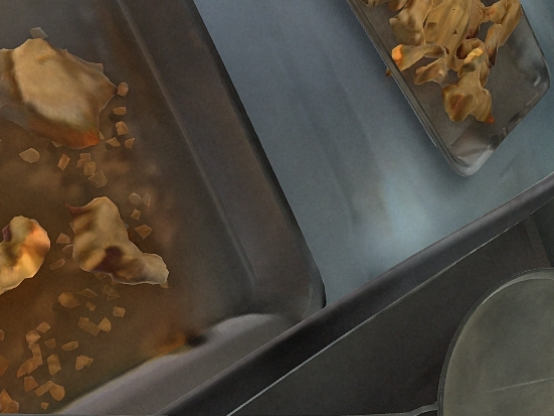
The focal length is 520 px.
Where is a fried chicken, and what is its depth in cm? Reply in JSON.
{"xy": [72, 93], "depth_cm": 27.0}
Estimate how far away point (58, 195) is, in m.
0.27
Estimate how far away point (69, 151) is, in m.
0.28
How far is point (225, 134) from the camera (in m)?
0.31
